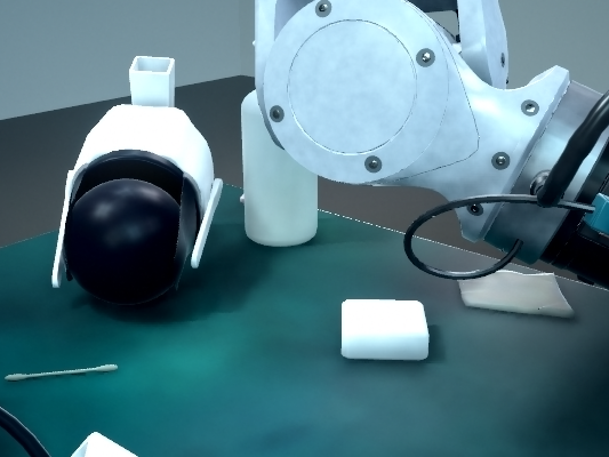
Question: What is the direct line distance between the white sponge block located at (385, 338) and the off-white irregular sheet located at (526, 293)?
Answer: Around 15.3 cm

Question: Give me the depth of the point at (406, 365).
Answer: Around 52.5 cm

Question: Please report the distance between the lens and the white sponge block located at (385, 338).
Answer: Around 52.2 cm

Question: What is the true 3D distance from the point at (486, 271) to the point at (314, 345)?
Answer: Around 24.9 cm

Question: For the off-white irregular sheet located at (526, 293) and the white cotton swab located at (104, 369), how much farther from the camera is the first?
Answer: Around 10.0 cm

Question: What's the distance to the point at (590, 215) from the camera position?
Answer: Around 26.6 cm

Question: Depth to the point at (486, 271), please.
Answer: Around 31.8 cm

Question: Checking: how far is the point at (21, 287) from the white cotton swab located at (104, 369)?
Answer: Around 16.6 cm

